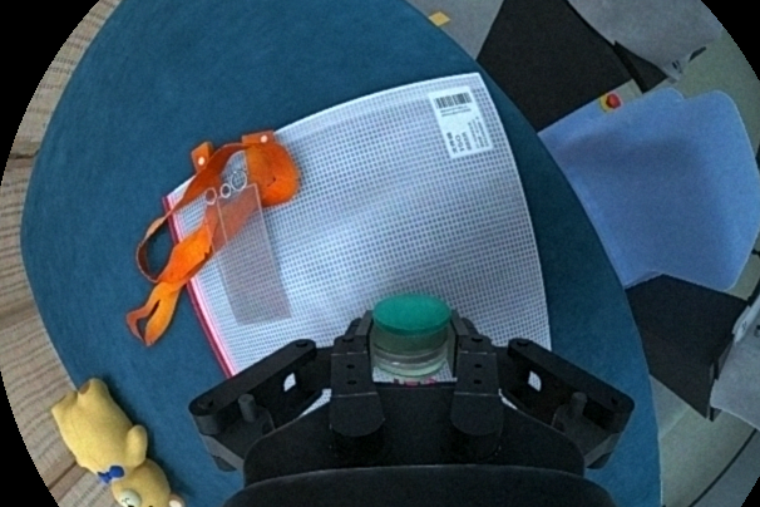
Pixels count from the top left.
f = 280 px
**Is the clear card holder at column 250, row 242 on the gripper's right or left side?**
left

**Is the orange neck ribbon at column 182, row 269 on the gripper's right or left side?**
left

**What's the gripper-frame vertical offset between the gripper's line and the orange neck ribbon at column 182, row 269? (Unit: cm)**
3.1 centimetres up

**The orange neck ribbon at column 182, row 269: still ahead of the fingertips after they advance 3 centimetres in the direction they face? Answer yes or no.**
no

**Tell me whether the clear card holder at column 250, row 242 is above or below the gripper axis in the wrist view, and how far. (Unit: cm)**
4.7 centimetres up

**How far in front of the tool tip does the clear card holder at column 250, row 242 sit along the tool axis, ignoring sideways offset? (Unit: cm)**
1.7 centimetres

